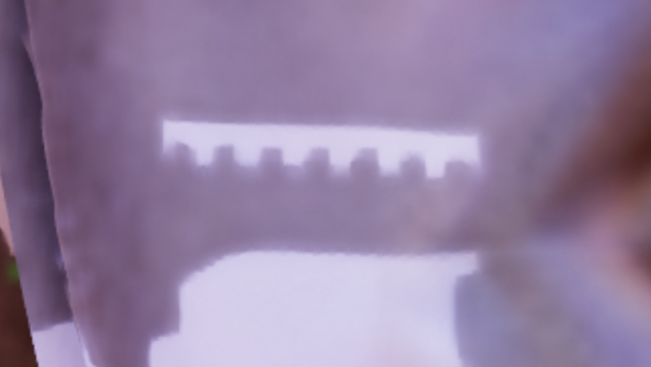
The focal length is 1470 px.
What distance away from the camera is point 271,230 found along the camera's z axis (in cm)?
12.5

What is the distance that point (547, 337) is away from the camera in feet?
0.415

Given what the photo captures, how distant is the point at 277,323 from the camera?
0.128 m

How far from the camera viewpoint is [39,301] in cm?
14.6

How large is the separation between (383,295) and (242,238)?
0.042 ft

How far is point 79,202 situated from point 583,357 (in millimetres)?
46

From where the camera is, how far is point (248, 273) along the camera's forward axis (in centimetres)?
12.7

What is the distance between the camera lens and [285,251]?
12.6 cm

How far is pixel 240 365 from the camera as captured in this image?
0.130 metres

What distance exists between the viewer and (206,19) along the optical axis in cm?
12.2

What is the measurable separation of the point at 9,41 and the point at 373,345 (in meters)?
0.044

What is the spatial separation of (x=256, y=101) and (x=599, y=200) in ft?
0.100

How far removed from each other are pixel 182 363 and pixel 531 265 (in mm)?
32

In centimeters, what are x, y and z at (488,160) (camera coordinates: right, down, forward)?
(1.4, -0.2, 12.2)

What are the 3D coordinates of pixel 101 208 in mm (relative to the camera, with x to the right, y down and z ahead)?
(-20, 2, 130)

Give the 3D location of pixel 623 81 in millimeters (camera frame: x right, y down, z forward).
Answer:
(25, -8, 121)

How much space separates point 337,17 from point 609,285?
0.033 m

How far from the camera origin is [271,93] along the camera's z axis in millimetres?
122
